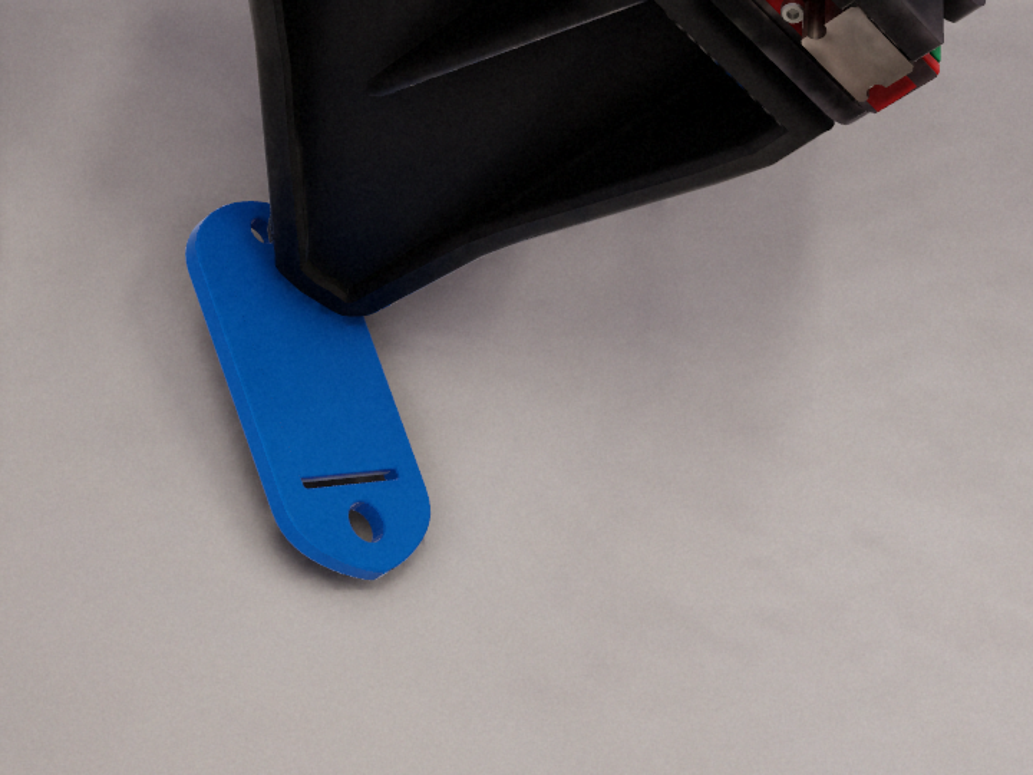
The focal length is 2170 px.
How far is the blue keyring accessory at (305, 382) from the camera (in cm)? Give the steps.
Real span: about 5.0 cm
Edges: (240, 202), (377, 578)
Span in pixels = sqrt((377 - 240)^2 + (578 - 202)^2) = 400 px
Distance = focal length * real span / span in pixels = 2170 * 5.0 / 400 = 27.1 cm
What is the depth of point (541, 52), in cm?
23.5
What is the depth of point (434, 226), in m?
0.257
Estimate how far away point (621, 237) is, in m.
0.310
